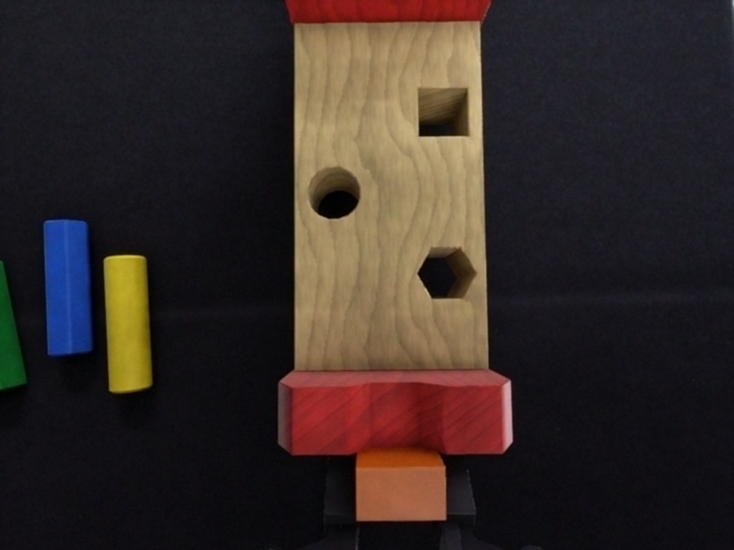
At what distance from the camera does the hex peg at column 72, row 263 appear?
18.2 cm
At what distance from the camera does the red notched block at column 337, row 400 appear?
10.8 cm
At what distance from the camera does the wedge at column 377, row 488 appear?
10.0 cm
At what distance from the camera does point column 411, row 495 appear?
10.0 cm
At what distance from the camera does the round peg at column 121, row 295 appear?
17.9 cm
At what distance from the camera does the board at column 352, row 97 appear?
14.0 cm
